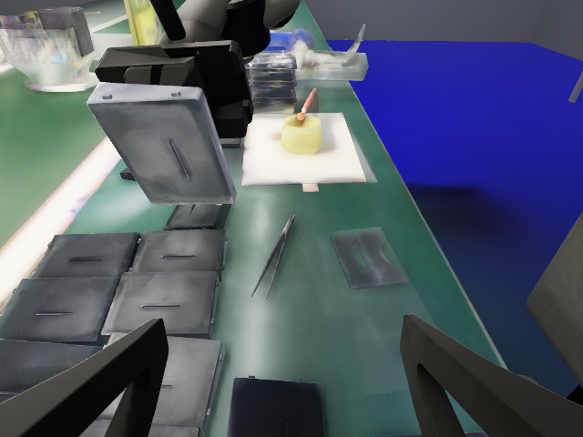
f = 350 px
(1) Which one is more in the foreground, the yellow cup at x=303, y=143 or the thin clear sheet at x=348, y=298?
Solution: thin clear sheet
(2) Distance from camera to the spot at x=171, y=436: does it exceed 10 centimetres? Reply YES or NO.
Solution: YES
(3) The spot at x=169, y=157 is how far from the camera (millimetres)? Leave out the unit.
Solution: 192
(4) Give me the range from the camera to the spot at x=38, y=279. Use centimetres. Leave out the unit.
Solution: 28.5
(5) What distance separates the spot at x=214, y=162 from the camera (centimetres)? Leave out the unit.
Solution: 19.3
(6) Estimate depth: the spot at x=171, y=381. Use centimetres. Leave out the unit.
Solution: 22.3
